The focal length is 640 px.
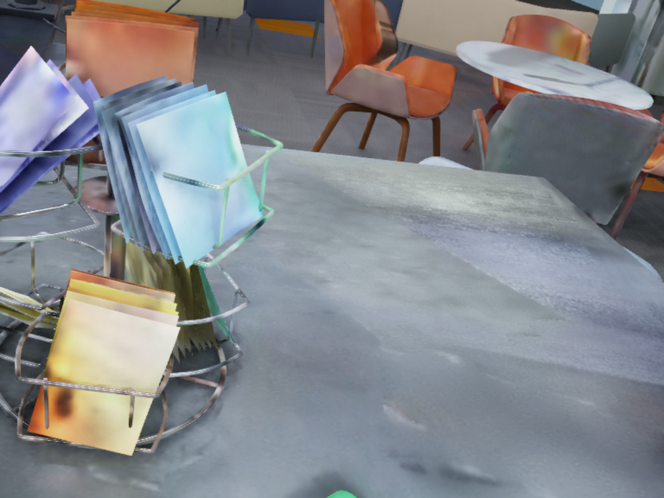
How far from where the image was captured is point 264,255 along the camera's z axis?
0.575m

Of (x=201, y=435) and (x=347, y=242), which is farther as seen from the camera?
(x=347, y=242)

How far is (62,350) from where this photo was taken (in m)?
0.342

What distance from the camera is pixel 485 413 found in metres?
0.450

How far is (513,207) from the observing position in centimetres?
79.5

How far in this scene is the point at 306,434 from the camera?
0.399m

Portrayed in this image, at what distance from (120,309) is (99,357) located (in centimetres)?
2.8

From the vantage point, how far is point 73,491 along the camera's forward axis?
13.05 inches

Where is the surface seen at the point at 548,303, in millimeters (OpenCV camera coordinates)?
(203, 51, 605)

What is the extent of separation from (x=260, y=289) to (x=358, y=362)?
0.109 m

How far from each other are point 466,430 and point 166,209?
257mm

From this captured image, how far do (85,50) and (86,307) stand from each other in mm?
138

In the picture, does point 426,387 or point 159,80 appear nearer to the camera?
point 159,80

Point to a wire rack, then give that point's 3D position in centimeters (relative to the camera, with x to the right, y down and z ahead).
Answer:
(98, 199), at (-12.6, -2.7, 34.8)

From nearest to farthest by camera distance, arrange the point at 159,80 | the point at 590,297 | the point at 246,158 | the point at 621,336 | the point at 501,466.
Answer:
1. the point at 159,80
2. the point at 501,466
3. the point at 621,336
4. the point at 590,297
5. the point at 246,158

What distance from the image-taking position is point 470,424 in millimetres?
436

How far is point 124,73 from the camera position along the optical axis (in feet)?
1.172

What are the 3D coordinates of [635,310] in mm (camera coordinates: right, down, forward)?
(296, 60, 627)
